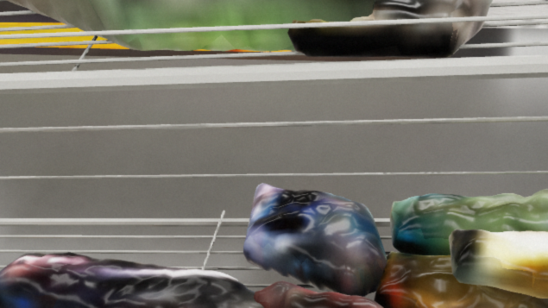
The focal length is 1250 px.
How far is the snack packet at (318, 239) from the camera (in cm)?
90.2
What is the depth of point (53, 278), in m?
0.848
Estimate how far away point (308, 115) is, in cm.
189.2
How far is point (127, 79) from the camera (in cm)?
61.9
